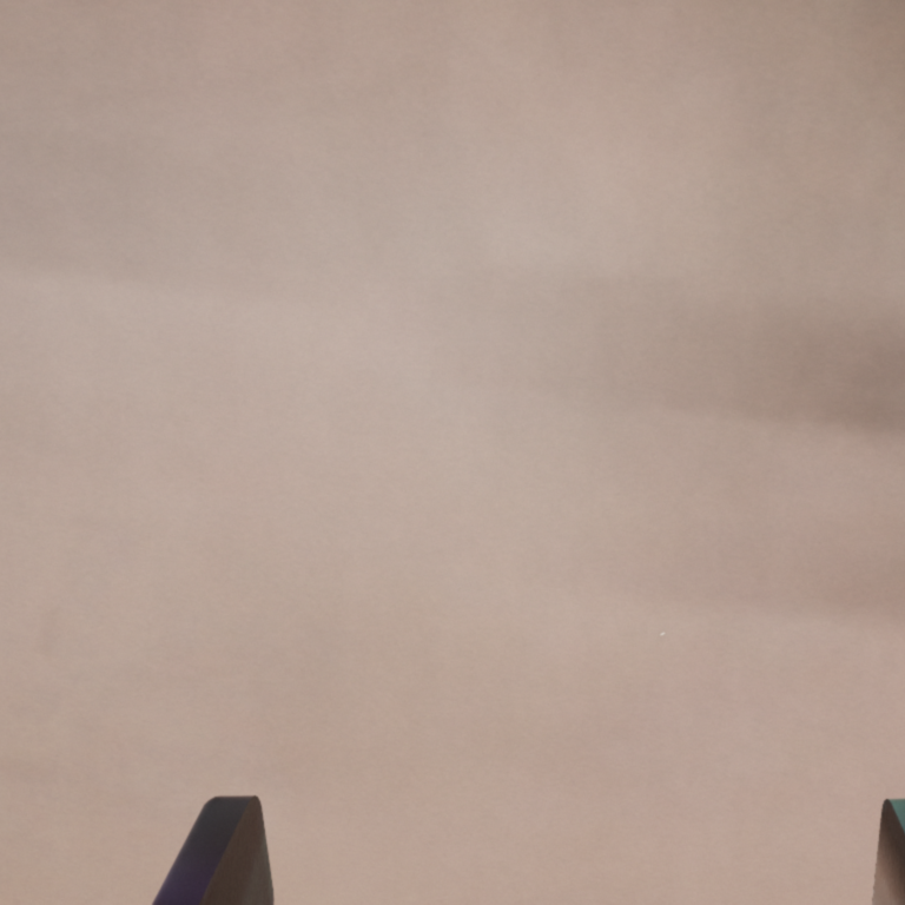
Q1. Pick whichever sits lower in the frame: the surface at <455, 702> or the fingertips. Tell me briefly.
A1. The fingertips are lower in the frame.

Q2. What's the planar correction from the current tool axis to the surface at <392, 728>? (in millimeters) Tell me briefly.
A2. Move the gripper 66 millimetres left and 112 millimetres down.

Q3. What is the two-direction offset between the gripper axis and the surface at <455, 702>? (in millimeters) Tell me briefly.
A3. Go 43 millimetres left and 101 millimetres down.

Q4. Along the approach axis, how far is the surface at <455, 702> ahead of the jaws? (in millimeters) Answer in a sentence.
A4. Moving straight along its axis, the tool tip reaches the level of the surface at <455, 702> after 191 millimetres.

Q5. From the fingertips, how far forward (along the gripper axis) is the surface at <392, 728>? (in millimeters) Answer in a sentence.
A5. The remaining forward travel before the fingers are even with the surface at <392, 728> is 191 millimetres.

